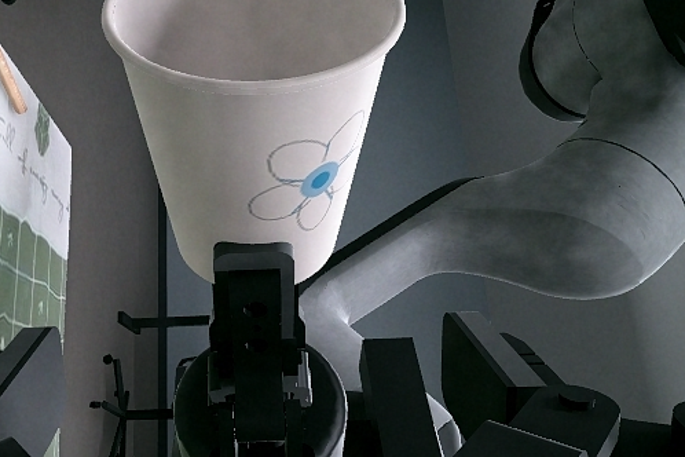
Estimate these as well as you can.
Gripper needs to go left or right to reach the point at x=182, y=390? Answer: left
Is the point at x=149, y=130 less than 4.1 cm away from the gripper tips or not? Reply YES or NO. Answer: NO
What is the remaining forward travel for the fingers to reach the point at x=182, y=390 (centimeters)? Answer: approximately 11.8 cm
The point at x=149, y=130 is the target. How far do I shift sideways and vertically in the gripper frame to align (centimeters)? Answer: left by 2.6 cm, up by 4.9 cm
